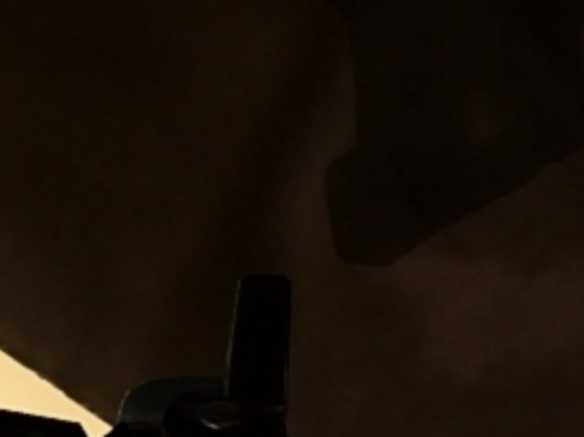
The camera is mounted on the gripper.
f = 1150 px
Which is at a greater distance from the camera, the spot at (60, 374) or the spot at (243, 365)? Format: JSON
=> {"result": "spot at (60, 374)"}
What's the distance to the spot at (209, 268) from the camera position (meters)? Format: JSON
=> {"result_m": 0.188}
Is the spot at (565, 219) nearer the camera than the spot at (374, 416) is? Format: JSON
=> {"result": true}
